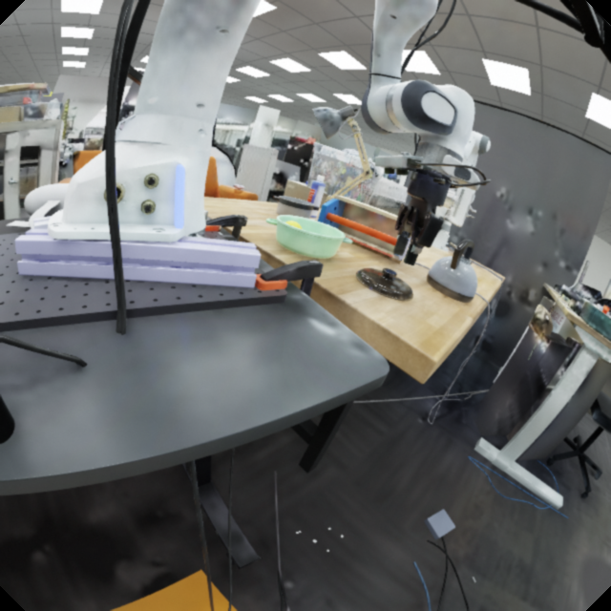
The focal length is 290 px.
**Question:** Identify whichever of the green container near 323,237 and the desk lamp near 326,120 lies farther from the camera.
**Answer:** The desk lamp.

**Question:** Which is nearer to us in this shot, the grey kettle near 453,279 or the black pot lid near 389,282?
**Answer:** The black pot lid.

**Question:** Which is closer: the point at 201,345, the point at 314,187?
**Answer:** The point at 201,345.

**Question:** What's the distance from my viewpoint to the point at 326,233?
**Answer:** 67.2 cm.

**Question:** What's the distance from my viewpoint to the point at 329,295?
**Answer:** 45.2 cm.

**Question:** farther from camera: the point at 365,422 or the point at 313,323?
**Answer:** The point at 365,422.

